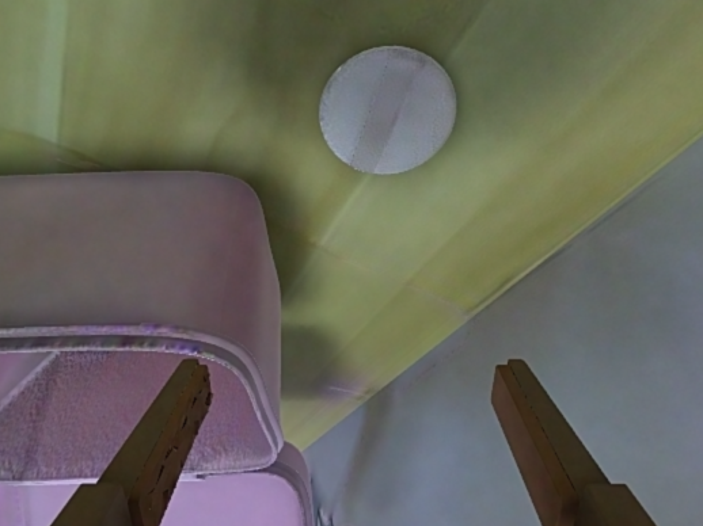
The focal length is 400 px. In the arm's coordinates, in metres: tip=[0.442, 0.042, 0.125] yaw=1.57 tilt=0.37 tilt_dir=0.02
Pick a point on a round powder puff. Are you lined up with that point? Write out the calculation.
Round powder puff: pixel (376, 133)
Where the gripper would land: (350, 159)
Gap right in the picture ≈ 0.011 m
Gap up in the picture ≈ 0.014 m
Picture right, in the arm's axes = (cos(yaw), sin(yaw)) = (cos(1.57), sin(1.57)) = (0.001, 1.000)
Picture up, in the arm's axes = (-sin(yaw), cos(yaw)) = (-1.000, 0.001)
Move = gap right × picture right + gap up × picture up = 0.011 × (0.001, 1.000) + 0.014 × (-1.000, 0.001) = (-0.014, 0.011) m
Goal = tip + move = (0.442, 0.042) + (-0.014, 0.011) = (0.428, 0.053) m
Distance to move = √((-0.014)² + 0.011²) = 0.018 m
Lined up (within 0.02 m)? 0.018 < 0.02, so yes
